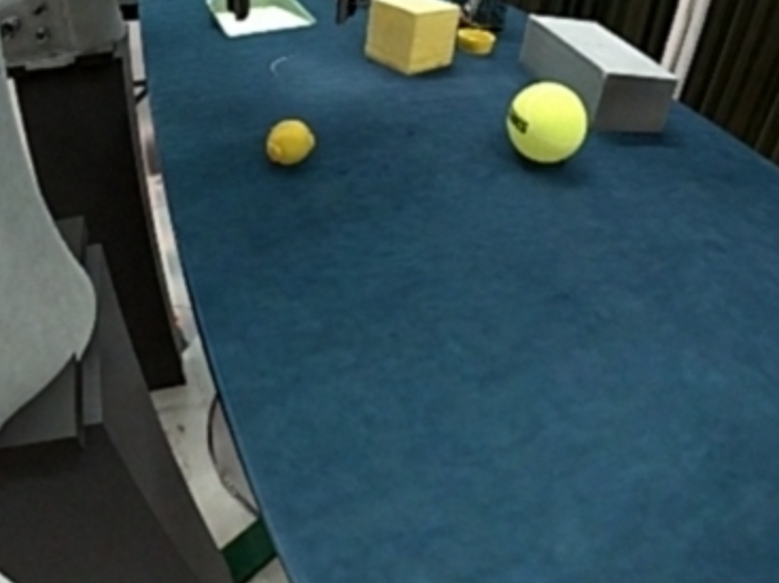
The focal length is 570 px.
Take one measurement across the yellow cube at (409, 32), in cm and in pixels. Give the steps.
Actual size: about 9.8 cm
Opposite edges: (367, 25), (453, 40)
Apparent size = sqrt((453 - 367)^2 + (40 - 25)^2) = 87 px
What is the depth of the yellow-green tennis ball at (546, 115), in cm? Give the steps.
Actual size: about 6.4 cm
Opposite edges: (546, 82), (546, 161)
Apparent size = 161 - 82 = 79 px
Distance from the camera = focal length * actual size / apparent size = 570 * 6.4 / 79 = 46.2 cm
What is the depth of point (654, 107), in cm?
56.1
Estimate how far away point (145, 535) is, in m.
0.30
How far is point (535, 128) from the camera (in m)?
0.44
